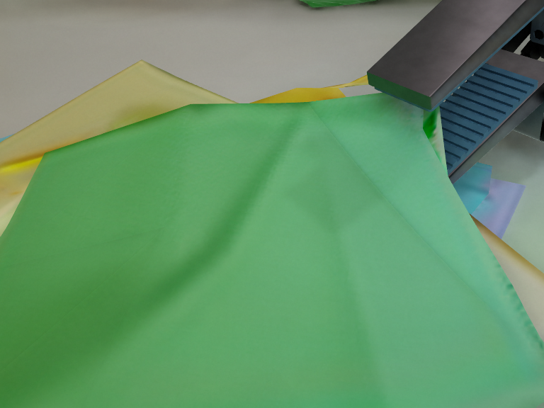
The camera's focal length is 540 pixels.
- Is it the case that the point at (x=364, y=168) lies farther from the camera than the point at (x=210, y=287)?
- yes
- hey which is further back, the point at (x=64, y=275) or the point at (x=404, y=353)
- the point at (x=64, y=275)
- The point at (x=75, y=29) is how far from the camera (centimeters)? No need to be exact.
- 49cm
